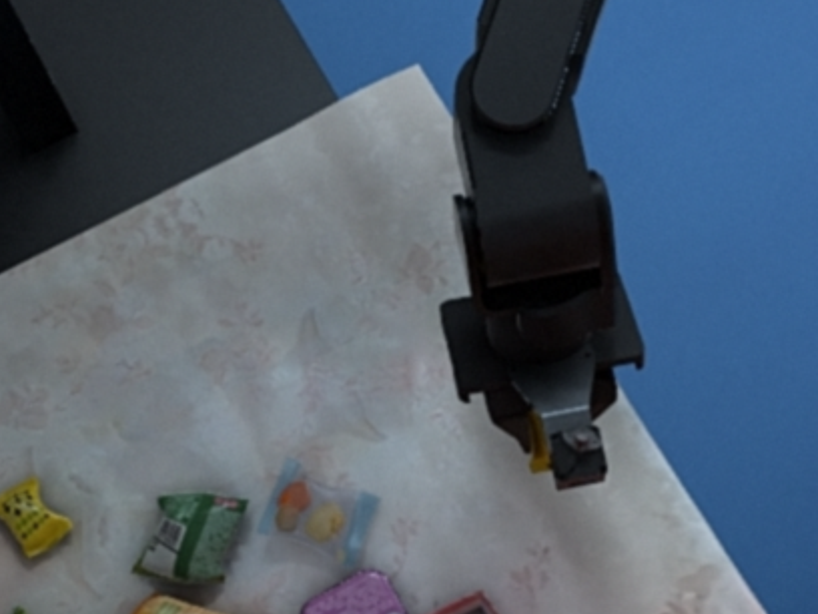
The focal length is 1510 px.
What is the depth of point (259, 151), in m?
1.039
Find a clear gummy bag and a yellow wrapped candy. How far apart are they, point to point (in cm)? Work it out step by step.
Clear gummy bag: pixel (345, 530), depth: about 93.6 cm
Yellow wrapped candy: pixel (27, 504), depth: about 94.2 cm
Offset in the image plane: about 19.9 cm
Depth offset = 94.2 - 93.6 = 0.6 cm
Total distance = sqrt(offset in the image plane^2 + depth offset^2) = sqrt(19.9^2 + 0.6^2) = 19.9 cm
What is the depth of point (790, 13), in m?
1.730
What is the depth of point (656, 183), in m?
1.663
